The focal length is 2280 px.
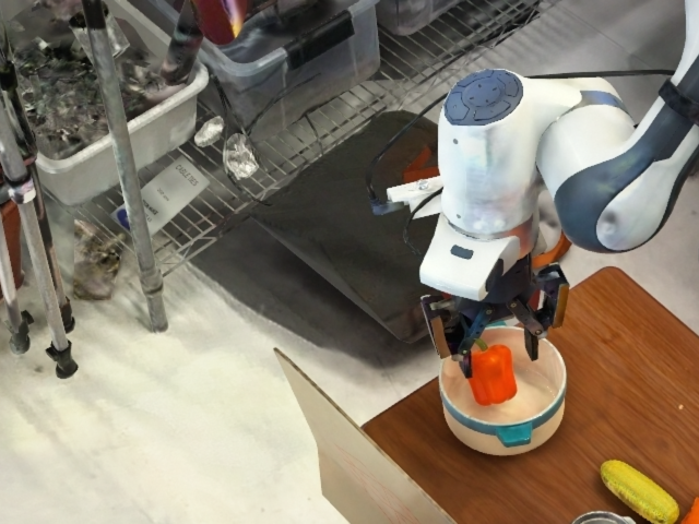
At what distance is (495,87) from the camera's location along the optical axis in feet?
6.544

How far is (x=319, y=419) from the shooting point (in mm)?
2210

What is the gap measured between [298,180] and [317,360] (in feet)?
0.875

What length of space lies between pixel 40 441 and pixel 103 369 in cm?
14.9

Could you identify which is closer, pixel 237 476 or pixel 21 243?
pixel 237 476

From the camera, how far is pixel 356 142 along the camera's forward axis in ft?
11.099

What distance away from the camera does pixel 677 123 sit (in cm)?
193.1

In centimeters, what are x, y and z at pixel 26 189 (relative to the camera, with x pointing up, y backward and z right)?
(9.5, -298.7, -42.2)

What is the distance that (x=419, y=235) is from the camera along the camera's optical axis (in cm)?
321.6

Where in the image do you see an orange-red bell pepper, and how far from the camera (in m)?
(490, 369), 2.248 m

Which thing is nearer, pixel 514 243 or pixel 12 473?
pixel 514 243

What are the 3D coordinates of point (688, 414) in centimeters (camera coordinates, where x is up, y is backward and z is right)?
(-15.1, -226.6, 33.6)

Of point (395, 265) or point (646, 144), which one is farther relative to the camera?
point (395, 265)

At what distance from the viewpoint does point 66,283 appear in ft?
11.352

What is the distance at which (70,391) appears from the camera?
332.3 cm

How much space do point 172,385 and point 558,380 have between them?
1.140 meters

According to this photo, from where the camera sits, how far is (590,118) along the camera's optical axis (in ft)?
6.573

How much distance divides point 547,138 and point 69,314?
57.92 inches

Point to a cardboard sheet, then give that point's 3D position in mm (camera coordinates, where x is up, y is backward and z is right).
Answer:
(369, 478), at (-209, -2204, 19)
